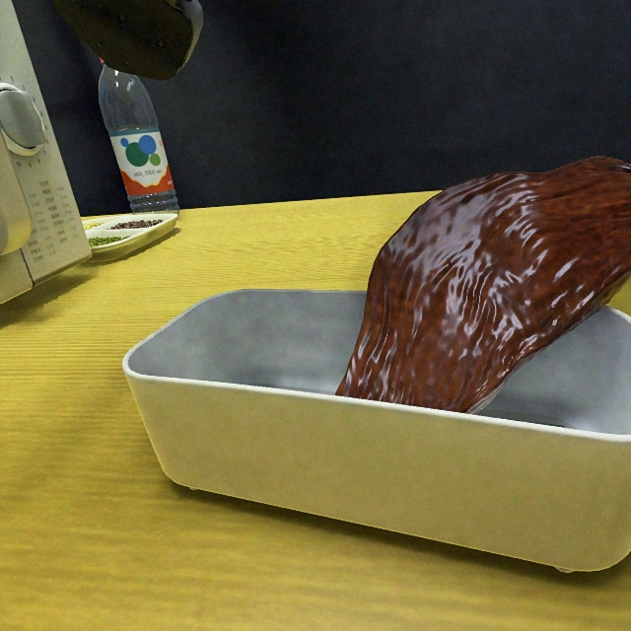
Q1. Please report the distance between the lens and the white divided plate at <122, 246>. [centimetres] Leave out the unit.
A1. 45.7

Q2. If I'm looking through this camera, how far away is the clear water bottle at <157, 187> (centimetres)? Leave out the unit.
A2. 59.2

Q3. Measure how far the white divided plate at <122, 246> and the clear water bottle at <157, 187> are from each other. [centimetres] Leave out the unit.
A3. 16.9

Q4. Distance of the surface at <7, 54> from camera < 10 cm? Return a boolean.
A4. false

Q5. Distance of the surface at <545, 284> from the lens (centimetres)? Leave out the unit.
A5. 13.5

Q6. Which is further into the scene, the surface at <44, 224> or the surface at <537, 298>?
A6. surface at <44, 224>

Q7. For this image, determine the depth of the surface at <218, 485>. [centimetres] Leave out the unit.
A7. 14.2

